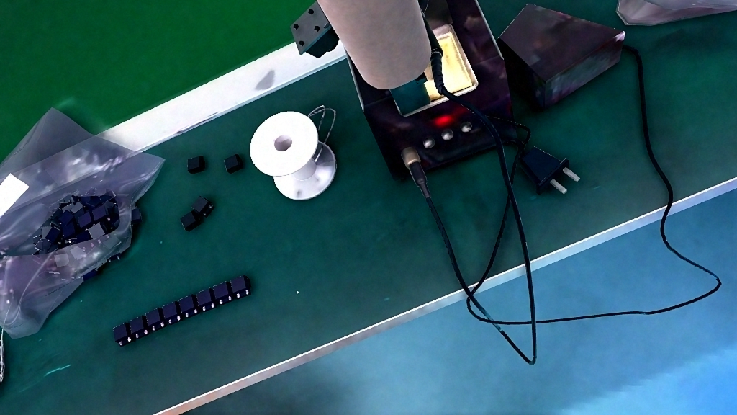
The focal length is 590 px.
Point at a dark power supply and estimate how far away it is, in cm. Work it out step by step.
Location: (543, 47)
Endpoints: (522, 10), (592, 78)
Apparent span = sqrt((592 - 522)^2 + (78 - 10)^2) = 98 px
Actual span ≈ 9.5 cm
Distance = focal length * actual span / apparent span = 590 * 9.5 / 98 = 57.2 cm
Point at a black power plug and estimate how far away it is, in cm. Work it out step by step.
Location: (537, 161)
Endpoints: (534, 146), (563, 194)
Apparent span = sqrt((563 - 534)^2 + (194 - 146)^2) = 56 px
Actual span ≈ 5.2 cm
Distance = focal length * actual span / apparent span = 590 * 5.2 / 56 = 54.8 cm
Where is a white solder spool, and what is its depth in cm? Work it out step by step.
Location: (291, 154)
Endpoints: (292, 111), (294, 199)
Apparent span = sqrt((294 - 292)^2 + (199 - 111)^2) = 88 px
Actual span ≈ 9.2 cm
Distance = focal length * actual span / apparent span = 590 * 9.2 / 88 = 61.7 cm
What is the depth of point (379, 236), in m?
0.581
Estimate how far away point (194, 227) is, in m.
0.636
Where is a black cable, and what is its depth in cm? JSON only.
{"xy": [669, 248], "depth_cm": 53.7}
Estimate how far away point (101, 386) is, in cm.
59.6
